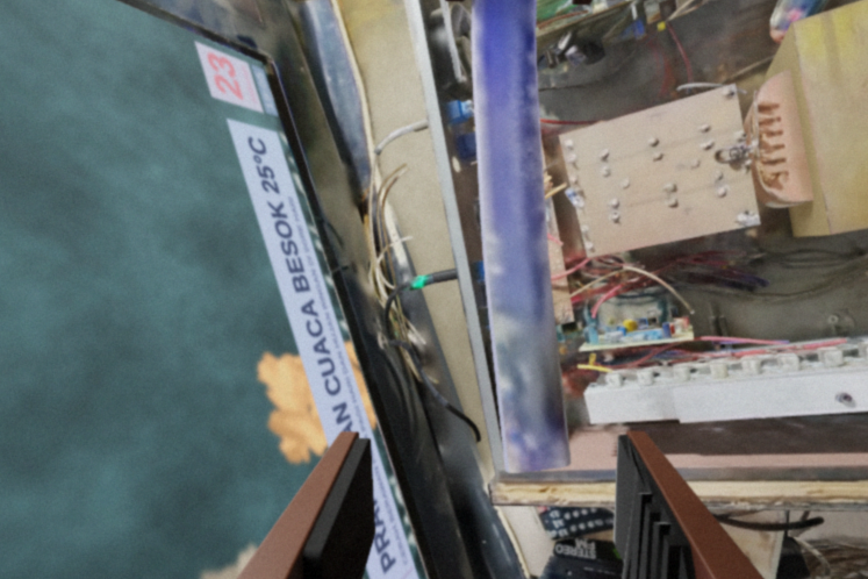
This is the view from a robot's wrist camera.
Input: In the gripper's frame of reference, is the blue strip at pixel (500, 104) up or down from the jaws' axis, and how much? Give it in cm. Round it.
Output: up by 9 centimetres
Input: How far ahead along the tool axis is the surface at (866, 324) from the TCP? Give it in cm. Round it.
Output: about 26 centimetres
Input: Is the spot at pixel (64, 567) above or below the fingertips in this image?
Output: below
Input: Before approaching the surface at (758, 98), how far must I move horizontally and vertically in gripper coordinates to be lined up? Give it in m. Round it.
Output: right by 0.18 metres; up by 0.12 metres
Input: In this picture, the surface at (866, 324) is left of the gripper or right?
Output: right
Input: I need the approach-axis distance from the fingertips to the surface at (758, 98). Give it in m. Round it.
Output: about 0.24 metres
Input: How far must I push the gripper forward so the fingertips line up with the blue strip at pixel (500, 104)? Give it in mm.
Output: about 13 millimetres
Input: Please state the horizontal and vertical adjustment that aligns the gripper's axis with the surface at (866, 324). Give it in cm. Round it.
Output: right by 30 centimetres; down by 4 centimetres
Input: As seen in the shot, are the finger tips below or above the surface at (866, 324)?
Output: below
